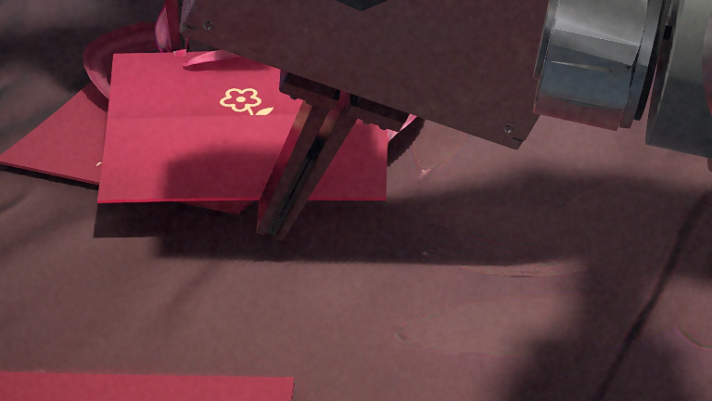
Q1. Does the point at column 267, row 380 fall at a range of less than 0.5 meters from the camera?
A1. no

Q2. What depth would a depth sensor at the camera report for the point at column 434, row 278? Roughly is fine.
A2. approx. 1.3 meters

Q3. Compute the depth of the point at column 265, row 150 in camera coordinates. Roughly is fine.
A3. approx. 1.3 meters

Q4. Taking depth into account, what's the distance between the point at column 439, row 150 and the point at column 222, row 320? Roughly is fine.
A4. approx. 0.2 meters

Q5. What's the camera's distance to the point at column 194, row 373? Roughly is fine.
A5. approx. 1.2 meters

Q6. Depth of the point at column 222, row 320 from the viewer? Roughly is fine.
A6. approx. 1.3 meters

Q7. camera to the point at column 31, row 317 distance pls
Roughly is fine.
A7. approx. 1.3 meters

